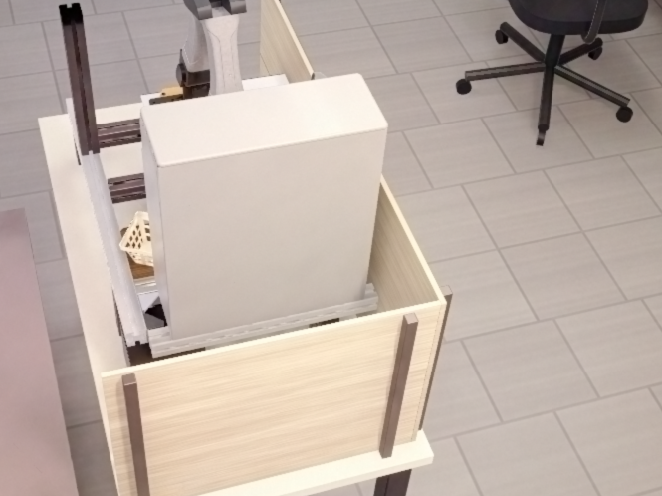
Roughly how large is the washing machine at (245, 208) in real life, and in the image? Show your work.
Physical size ≈ 39.5 cm
Opposite edges: (149, 224), (379, 188)
Size in the image = sqrt((379 - 149)^2 + (224 - 188)^2) = 233 px
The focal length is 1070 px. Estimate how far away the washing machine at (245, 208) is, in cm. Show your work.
Depth = focal length * physical size / size in the image = 1070 * 39.5 / 233 = 181.4 cm
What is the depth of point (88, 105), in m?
2.173
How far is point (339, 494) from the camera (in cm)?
278.4
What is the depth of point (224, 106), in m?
1.729
